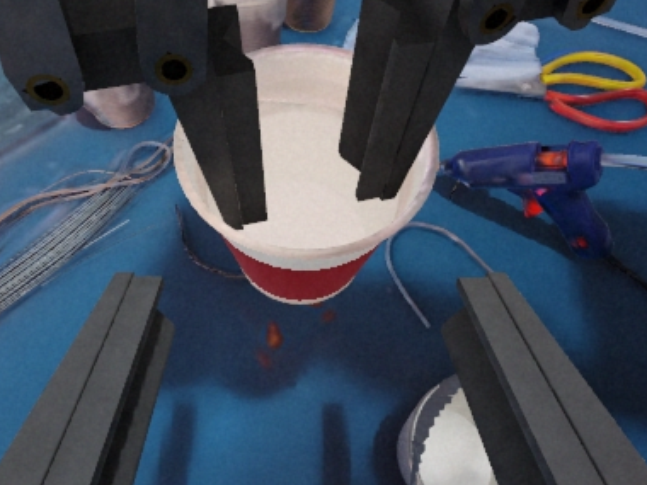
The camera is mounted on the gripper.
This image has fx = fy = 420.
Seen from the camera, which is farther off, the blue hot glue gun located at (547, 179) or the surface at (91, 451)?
the blue hot glue gun located at (547, 179)
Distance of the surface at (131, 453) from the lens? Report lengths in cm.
9cm
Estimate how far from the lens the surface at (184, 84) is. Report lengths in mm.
67mm
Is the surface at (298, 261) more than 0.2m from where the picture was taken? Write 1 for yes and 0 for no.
0
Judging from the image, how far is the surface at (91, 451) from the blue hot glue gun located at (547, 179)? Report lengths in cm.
31cm
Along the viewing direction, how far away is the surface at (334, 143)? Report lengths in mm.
163mm
